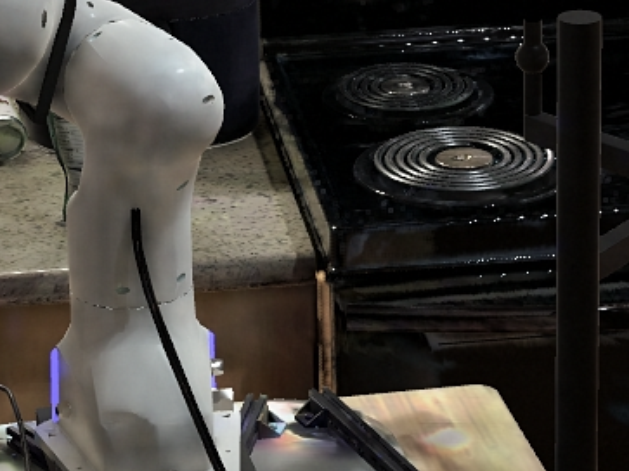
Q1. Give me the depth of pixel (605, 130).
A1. 3.68 m.

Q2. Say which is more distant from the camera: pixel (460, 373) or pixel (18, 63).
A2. Pixel (460, 373).

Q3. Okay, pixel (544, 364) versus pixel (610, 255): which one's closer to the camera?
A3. Pixel (610, 255).

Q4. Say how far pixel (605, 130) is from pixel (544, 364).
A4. 0.32 m.

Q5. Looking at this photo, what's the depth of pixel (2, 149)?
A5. 3.78 m.

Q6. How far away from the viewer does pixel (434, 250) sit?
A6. 3.42 m.

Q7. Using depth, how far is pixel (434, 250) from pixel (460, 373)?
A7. 0.14 m.

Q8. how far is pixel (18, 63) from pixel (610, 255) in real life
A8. 0.52 m.

